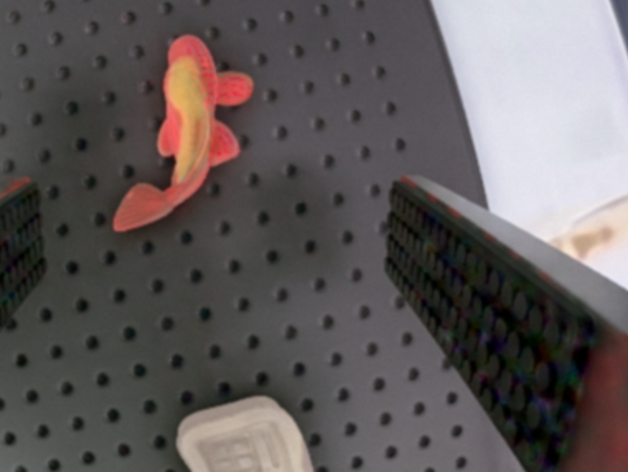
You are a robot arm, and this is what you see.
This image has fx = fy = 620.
distance camera the red fish figurine seen at (201, 147)
Answer in metres. Just the number. 0.189
distance camera the spot at pixel (256, 235)
Answer in metres. Just the number. 0.202
distance camera the spot at pixel (327, 162)
Answer in metres. Just the number. 0.208
distance camera the spot at pixel (22, 146)
Answer in metres. Just the number. 0.189
distance camera the spot at pixel (460, 246)
Answer in metres. Just the number. 0.087
distance camera the spot at pixel (500, 391)
Answer in metres. Just the number. 0.074
Depth estimate for the spot at pixel (314, 159), please. Answer in metres. Just the number. 0.206
Please compute the straight-line distance between the spot at pixel (327, 162) and the red fish figurine seen at (201, 147). Answer in metres. Just the number. 0.043
